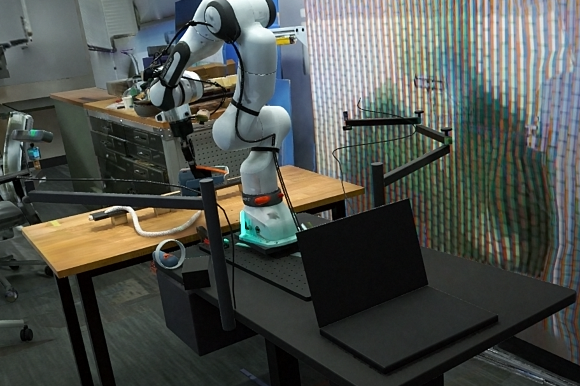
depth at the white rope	8 ft
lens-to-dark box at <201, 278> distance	6 ft
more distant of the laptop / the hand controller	the hand controller
